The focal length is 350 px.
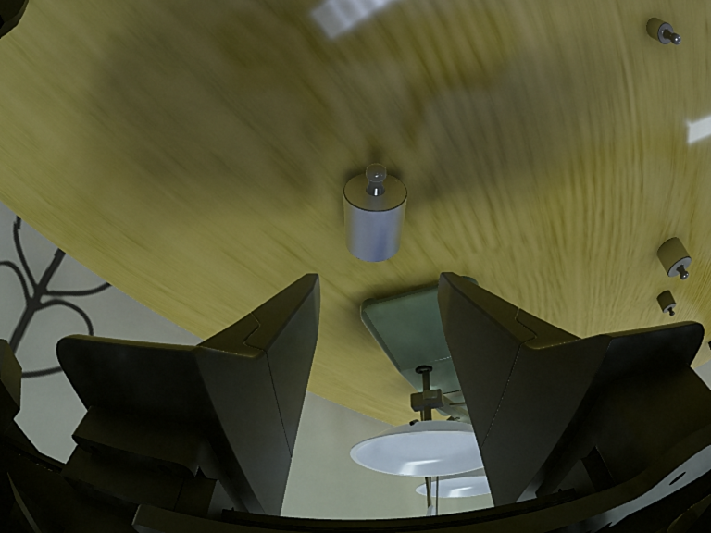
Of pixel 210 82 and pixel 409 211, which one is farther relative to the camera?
pixel 409 211

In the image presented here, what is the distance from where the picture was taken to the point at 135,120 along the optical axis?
0.345ft

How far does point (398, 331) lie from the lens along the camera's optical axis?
190 millimetres

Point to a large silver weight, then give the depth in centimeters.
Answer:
[372,212], 11.5 centimeters

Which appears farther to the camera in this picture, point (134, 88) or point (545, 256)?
point (545, 256)

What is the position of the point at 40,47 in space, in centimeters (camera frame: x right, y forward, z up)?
(-11.9, 7.2, 8.3)

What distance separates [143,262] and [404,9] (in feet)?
0.58

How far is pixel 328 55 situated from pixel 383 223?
60mm

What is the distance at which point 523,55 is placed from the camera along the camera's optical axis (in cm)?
8.9

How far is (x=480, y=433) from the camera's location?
0.255 ft

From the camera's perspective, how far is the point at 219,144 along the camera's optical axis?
0.12 m

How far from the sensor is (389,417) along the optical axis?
418 mm

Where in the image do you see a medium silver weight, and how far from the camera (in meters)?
(679, 262), 0.145 meters

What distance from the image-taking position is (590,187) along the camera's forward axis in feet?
0.43

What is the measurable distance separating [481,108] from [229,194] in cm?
10.5

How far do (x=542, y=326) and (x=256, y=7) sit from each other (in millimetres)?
115

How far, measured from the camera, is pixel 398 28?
86 millimetres

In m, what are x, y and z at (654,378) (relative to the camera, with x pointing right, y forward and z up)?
(0.049, 0.039, -0.018)

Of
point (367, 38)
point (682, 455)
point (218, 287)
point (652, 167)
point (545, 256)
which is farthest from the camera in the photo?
point (218, 287)
